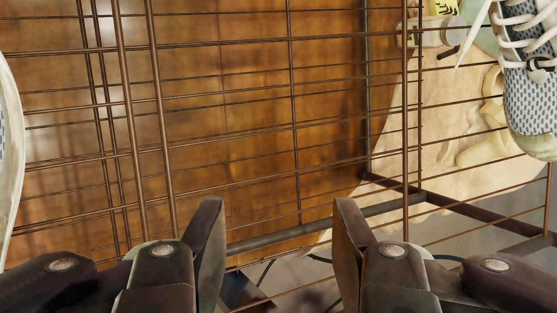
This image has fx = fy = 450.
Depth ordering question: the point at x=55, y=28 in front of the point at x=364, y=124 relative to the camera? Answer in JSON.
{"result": true}
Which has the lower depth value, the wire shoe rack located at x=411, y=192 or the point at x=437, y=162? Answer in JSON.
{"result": "wire shoe rack located at x=411, y=192"}
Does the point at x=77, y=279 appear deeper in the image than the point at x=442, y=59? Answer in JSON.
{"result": false}
